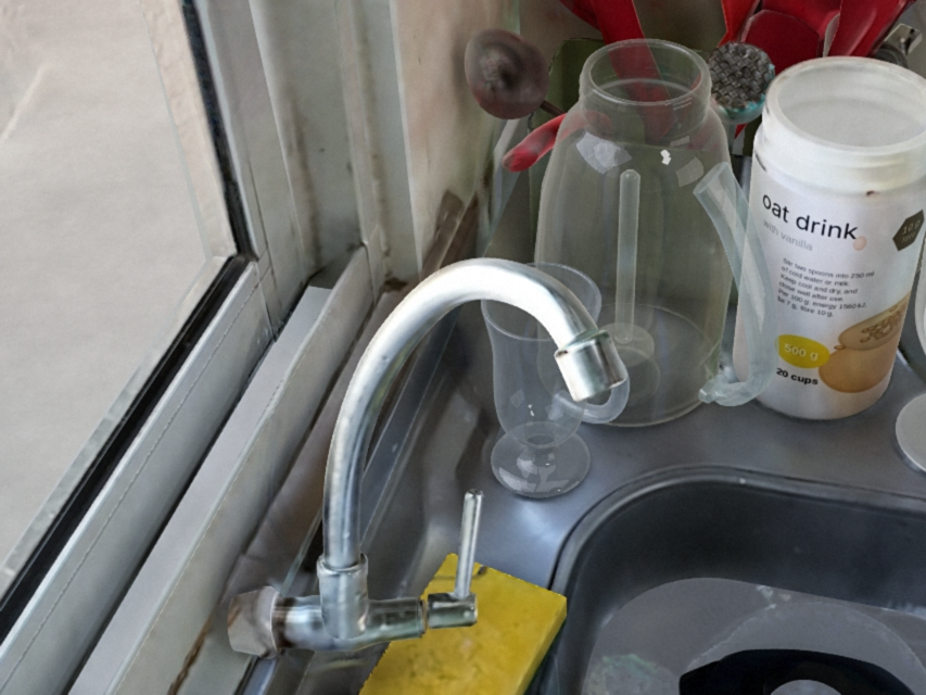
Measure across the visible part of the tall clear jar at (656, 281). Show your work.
True size: about 22.4 cm
Endpoints: (588, 57), (695, 407)
Apparent size = sqrt((695 - 588)^2 + (407 - 57)^2) = 366 px
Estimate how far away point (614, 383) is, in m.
0.467
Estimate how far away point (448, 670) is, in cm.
63.4
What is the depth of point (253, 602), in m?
0.595
